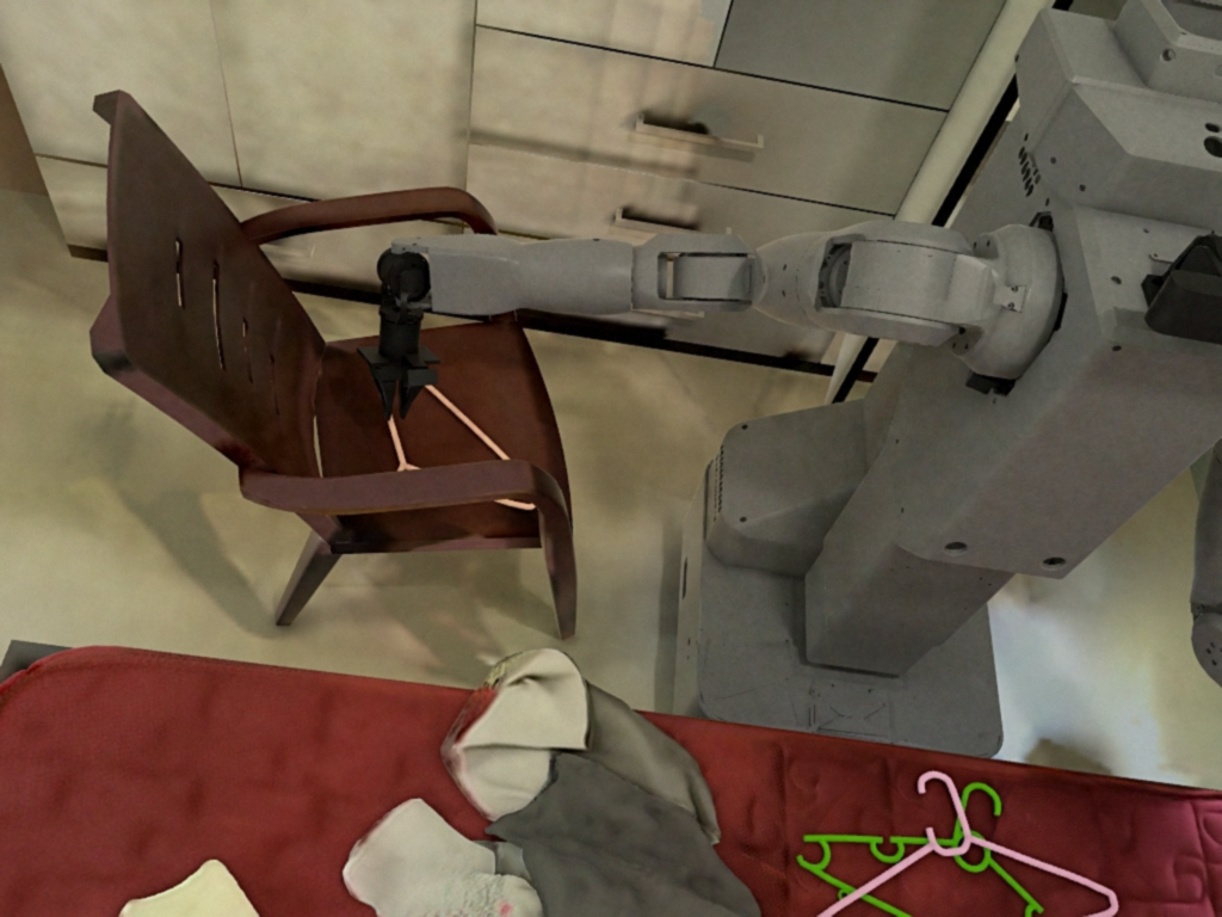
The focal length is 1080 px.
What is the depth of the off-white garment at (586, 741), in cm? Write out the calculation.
Physical size ≈ 29.9 cm
Edge pixels: (451, 727), (690, 753)
Apparent size = √((690 - 451)² + (753 - 727)²) = 240 px
Distance from the camera = focal length · physical size / apparent size = 1080 · 29.9 / 240 = 134.6 cm
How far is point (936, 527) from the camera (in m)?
1.241
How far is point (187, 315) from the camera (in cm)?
131.4
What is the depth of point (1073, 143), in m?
1.007
